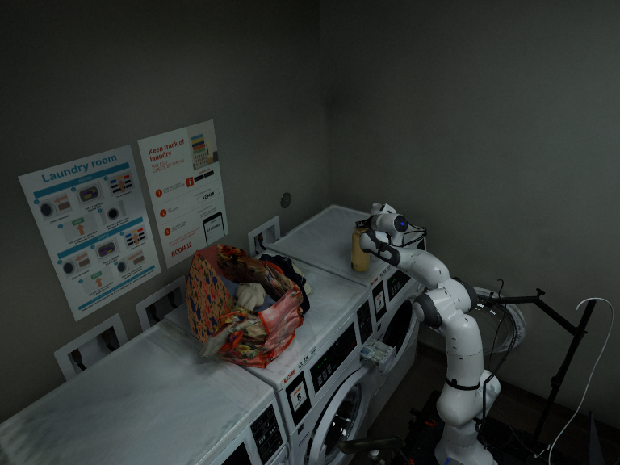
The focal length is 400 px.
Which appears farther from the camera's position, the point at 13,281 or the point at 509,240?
the point at 509,240

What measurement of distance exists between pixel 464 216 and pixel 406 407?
130.7cm

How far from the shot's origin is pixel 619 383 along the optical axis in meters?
2.199

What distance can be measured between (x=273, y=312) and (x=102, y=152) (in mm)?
861

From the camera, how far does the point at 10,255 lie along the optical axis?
1.298 m

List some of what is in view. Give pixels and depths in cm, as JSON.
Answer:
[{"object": "open detergent drawer", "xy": [383, 358], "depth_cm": 185.9}]

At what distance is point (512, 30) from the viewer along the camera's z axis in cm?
181.8

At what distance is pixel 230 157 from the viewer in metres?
2.013

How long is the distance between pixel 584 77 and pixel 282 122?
1472mm

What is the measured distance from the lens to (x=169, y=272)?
73.86 inches

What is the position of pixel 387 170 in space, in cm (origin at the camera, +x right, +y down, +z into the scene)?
(48.3, -38.7, 248.3)

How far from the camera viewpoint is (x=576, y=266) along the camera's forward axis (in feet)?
6.823

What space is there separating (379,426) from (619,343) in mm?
1418

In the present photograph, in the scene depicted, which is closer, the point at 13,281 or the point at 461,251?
the point at 13,281

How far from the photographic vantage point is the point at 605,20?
1.624 metres

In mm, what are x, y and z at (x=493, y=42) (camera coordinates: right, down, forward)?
(870, -901, 1879)

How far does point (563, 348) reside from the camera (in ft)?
7.556
